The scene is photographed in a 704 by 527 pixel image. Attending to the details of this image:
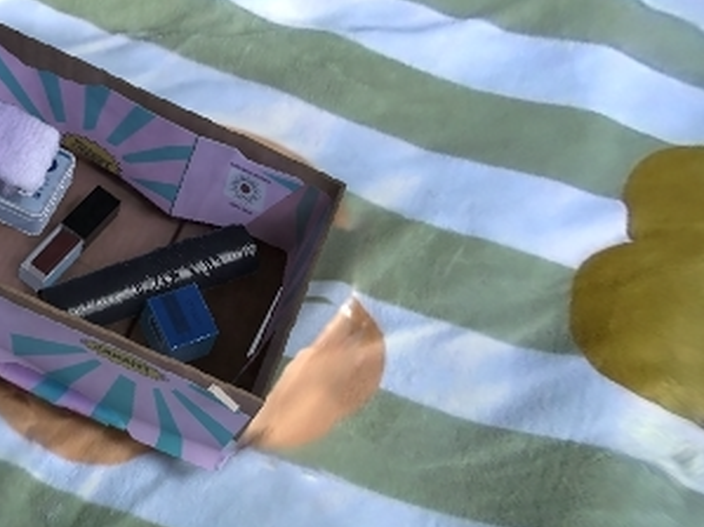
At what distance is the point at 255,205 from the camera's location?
795 millimetres

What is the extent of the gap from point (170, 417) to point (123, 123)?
0.205 meters

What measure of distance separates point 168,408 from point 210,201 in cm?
15.9

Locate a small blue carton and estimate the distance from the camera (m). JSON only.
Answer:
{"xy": [196, 330], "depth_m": 0.741}

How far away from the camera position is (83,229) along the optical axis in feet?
2.518

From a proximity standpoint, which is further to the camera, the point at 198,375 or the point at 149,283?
the point at 149,283

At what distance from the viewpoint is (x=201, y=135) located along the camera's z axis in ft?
2.516

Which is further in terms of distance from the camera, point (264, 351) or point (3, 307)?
point (264, 351)

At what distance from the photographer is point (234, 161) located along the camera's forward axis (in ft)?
2.503

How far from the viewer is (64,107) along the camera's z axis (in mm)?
786

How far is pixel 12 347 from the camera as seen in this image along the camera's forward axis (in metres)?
0.718

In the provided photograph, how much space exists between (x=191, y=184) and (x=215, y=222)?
0.038m

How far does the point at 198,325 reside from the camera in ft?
2.436

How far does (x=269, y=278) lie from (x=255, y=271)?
19 millimetres

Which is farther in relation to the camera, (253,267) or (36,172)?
(253,267)

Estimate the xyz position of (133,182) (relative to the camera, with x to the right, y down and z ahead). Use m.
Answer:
(-0.156, -0.058, 0.811)

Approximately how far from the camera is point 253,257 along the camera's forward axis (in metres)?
0.792

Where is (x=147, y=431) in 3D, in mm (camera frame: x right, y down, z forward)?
(-132, 108, 736)

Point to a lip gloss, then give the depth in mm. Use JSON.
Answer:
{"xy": [36, 264], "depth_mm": 746}
